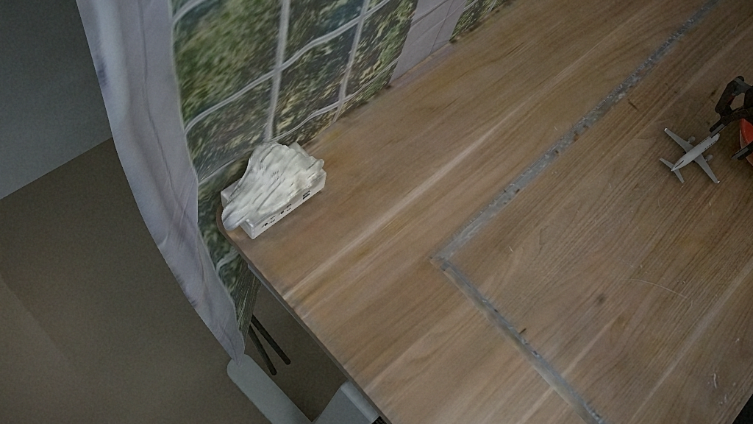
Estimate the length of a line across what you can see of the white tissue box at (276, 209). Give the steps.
Physical size ≈ 14.3 cm
Edge pixels: (245, 232), (326, 174)
Size in the image = √((326 − 245)² + (232 − 174)²) = 100 px
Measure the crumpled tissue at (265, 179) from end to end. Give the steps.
Physical size ≈ 14.2 cm
Edge pixels: (222, 219), (296, 151)
Size in the image = √((296 − 222)² + (219 − 151)²) = 100 px
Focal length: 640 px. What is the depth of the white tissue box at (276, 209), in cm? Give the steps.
Depth = focal length × physical size ÷ size in the image = 640 × 14.3 ÷ 100 = 91.5 cm
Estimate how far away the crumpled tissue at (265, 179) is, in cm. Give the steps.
Depth = focal length × physical size ÷ size in the image = 640 × 14.2 ÷ 100 = 90.9 cm
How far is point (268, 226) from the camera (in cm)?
92.3
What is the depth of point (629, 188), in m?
1.081
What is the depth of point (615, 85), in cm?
117.4
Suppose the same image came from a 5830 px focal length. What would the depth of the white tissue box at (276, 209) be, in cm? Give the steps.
Depth = focal length × physical size ÷ size in the image = 5830 × 14.3 ÷ 100 = 833.7 cm
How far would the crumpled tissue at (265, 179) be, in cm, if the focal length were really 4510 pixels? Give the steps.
Depth = focal length × physical size ÷ size in the image = 4510 × 14.2 ÷ 100 = 640.4 cm
